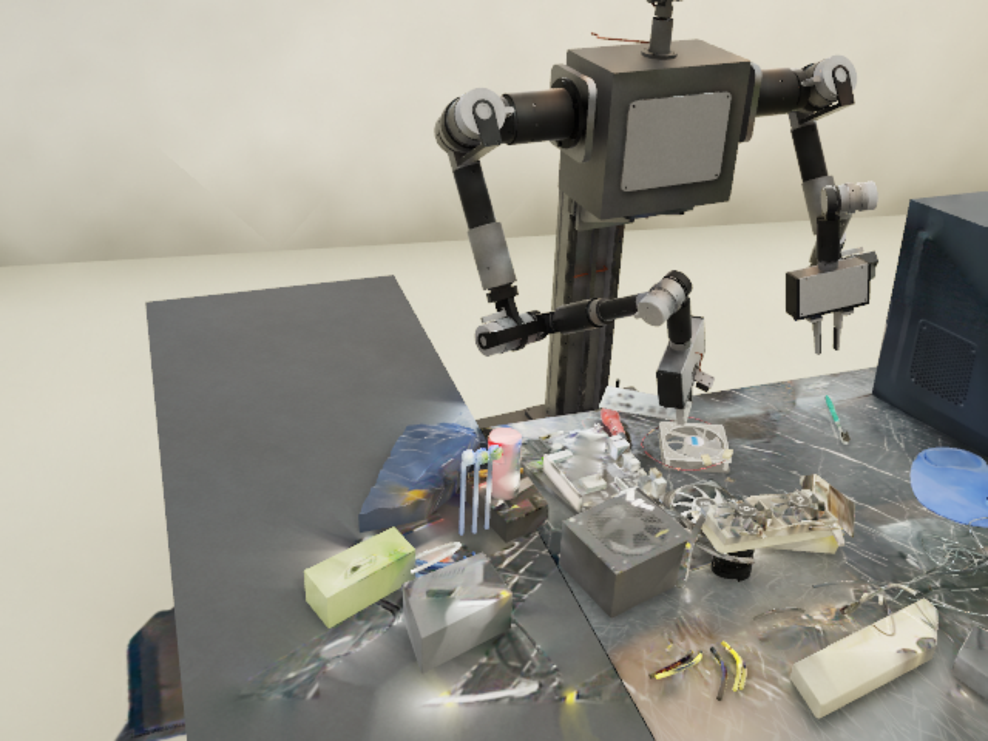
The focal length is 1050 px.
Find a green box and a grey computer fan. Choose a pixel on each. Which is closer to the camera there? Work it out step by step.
Green box: at (338, 582), depth: about 153.1 cm
Grey computer fan: at (673, 459), depth: about 189.2 cm
Comparison: 153.1 < 189.2
Answer: green box
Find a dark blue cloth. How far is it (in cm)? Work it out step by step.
Pixel: (420, 450)
Opposite edges: (384, 463), (450, 498)
Apparent size = sqrt((450 - 384)^2 + (498 - 463)^2) = 75 px
True size: about 13.0 cm
Depth = focal length * true size / apparent size = 1050 * 13.0 / 75 = 182.0 cm
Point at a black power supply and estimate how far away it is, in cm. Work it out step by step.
Pixel: (627, 547)
Opposite edges: (628, 489), (667, 589)
Apparent size = sqrt((667 - 628)^2 + (589 - 489)^2) = 107 px
True size: about 17.2 cm
Depth = focal length * true size / apparent size = 1050 * 17.2 / 107 = 168.8 cm
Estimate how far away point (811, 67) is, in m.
2.136
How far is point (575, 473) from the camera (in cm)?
187.0
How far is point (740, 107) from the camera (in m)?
2.013
